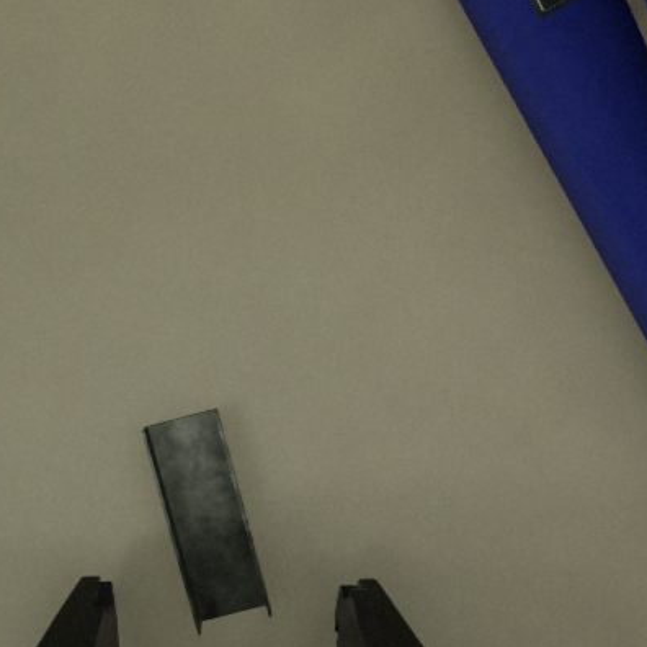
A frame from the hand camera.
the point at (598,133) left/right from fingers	Right by 5.3 centimetres
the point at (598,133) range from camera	11.5 centimetres
